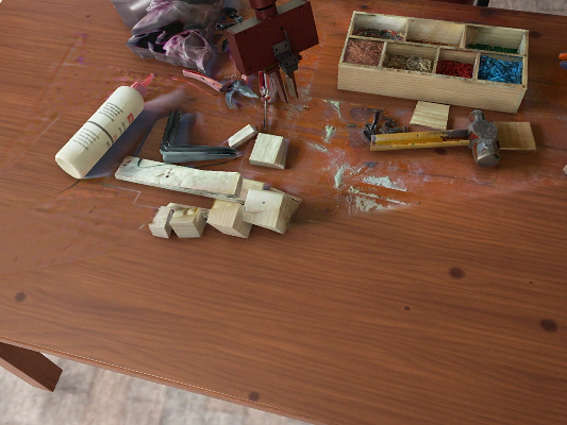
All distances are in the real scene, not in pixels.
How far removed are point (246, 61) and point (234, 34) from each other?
0.158ft

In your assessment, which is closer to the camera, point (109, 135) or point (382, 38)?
point (109, 135)

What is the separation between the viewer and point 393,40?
1.044 m

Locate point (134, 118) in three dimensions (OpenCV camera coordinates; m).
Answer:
(-0.269, -0.170, 1.037)

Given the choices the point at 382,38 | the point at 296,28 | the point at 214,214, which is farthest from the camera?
the point at 382,38

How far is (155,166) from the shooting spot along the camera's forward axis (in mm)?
986

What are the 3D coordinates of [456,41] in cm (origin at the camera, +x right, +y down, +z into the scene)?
(32.3, -31.8, 109.1)

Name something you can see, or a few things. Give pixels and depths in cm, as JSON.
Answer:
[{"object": "wood block", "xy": [280, 205], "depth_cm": 91.8}, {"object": "white glue bottle", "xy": [118, 114], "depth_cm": 100.2}, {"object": "hammer", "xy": [482, 132], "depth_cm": 96.0}, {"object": "wooden compartment box", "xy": [380, 80], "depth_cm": 103.0}]

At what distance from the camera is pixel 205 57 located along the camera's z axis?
1116 mm

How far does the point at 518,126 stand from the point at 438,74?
162mm

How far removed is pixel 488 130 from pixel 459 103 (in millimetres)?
96

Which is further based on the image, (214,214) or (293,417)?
(214,214)

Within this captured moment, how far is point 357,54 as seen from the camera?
103.6 cm

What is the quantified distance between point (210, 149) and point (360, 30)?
37.8cm

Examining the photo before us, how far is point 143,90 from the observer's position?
3.440ft

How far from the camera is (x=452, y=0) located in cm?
143.0

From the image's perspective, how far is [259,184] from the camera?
95.6cm

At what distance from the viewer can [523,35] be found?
1.045 metres
